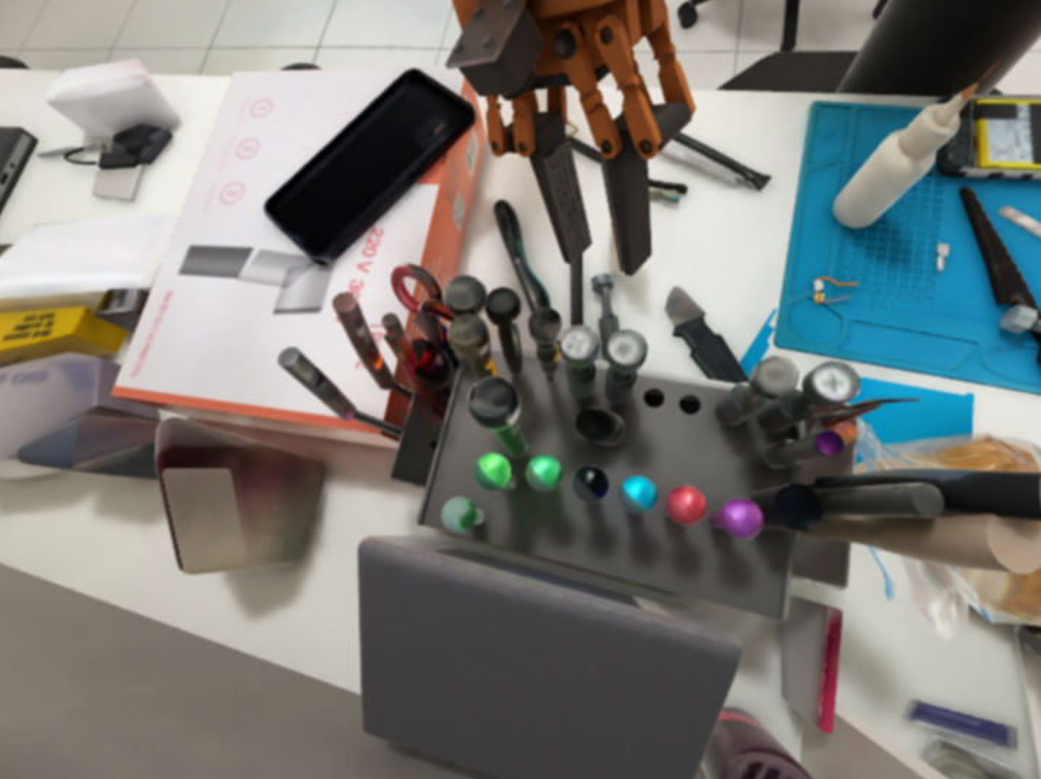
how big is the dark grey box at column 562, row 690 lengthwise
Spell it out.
Sixteen centimetres.
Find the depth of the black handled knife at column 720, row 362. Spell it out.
Thirty-five centimetres.
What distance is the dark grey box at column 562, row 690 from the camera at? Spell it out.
Twenty-one centimetres.
